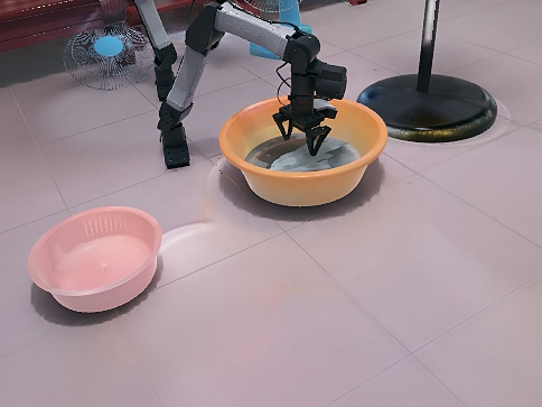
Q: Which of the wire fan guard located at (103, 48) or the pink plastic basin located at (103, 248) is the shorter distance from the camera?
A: pink plastic basin
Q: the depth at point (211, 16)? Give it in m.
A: 1.17
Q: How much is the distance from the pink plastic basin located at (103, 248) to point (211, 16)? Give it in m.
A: 0.58
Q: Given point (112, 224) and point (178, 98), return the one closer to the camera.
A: point (112, 224)
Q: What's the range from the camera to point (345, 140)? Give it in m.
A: 1.43
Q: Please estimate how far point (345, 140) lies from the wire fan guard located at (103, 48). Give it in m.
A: 1.06
